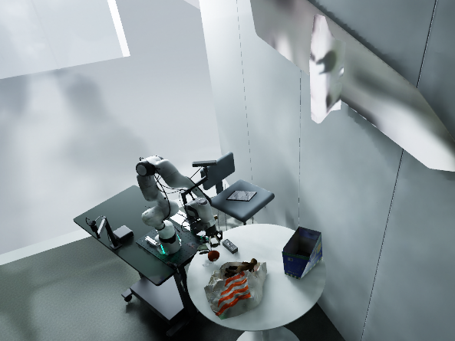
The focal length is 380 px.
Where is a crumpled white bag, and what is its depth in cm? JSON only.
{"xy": [238, 295], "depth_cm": 221.5}
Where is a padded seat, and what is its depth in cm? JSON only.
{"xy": [242, 208], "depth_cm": 329.5}
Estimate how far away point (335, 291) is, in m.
3.091
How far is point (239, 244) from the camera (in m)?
2.640
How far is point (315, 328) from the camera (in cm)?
335.0
